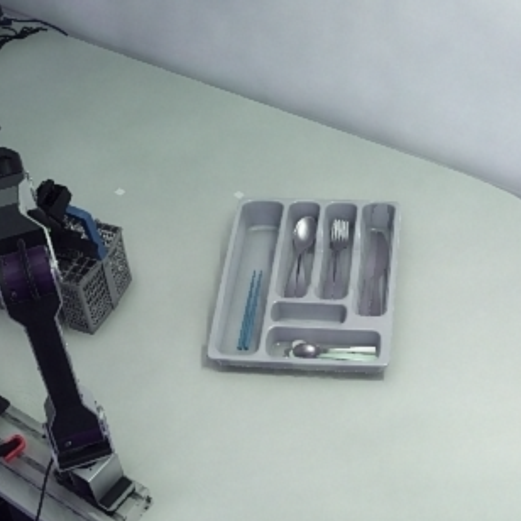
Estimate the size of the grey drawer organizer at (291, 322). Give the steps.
Real size ≈ 28.7 cm
Opposite edges: (221, 277), (395, 288)
Apparent size = √((395 − 221)² + (288 − 277)²) = 174 px
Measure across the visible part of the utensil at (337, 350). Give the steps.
Real size ≈ 13.2 cm
Opposite edges: (292, 350), (375, 350)
Apparent size = 375 − 292 = 83 px
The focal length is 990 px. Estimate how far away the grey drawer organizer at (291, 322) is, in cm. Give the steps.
Distance from the camera = focal length × real size ÷ apparent size = 990 × 28.7 ÷ 174 = 163.3 cm
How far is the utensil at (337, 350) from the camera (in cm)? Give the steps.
Distance from the camera = focal length × real size ÷ apparent size = 990 × 13.2 ÷ 83 = 157.4 cm
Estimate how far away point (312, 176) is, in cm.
189.5
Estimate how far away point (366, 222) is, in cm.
176.0
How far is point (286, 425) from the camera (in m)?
1.506
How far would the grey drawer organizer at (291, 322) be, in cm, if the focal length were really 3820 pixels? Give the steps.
Distance from the camera = focal length × real size ÷ apparent size = 3820 × 28.7 ÷ 174 = 630.1 cm
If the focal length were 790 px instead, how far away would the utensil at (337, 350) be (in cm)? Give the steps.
Distance from the camera = focal length × real size ÷ apparent size = 790 × 13.2 ÷ 83 = 125.6 cm
